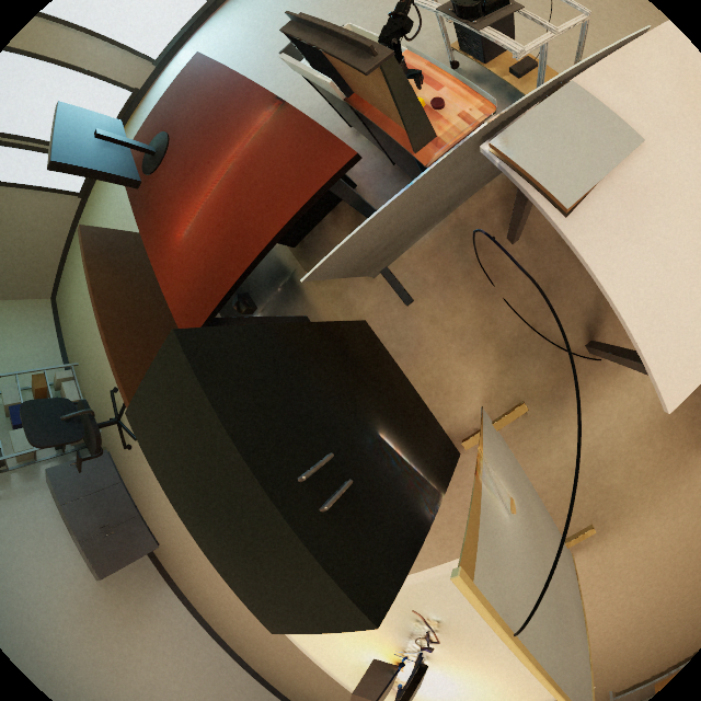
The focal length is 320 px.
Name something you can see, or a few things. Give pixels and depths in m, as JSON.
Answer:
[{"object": "thin rectangular slab", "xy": [571, 128], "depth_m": 0.429}]

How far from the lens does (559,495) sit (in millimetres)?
1120

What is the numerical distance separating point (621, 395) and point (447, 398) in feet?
2.61

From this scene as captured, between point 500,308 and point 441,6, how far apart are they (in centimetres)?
117.7

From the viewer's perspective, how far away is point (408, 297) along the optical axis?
4.328 ft

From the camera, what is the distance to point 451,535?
1347 mm

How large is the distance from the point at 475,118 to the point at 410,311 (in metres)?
0.83

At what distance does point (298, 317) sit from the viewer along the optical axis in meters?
1.48

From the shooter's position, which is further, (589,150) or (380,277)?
(380,277)

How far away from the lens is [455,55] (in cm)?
106.7

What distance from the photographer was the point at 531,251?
110.1 centimetres

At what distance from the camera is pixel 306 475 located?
543mm

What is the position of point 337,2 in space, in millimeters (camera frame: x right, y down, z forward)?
(-88, -2440, 1251)

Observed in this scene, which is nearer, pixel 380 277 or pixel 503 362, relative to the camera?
pixel 503 362

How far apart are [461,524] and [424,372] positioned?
2.569 ft

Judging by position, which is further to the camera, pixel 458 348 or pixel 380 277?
pixel 380 277

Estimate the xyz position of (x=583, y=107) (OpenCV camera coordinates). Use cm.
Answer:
(50.0, -52.1, 40.4)

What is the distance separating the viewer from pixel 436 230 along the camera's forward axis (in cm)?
125.5
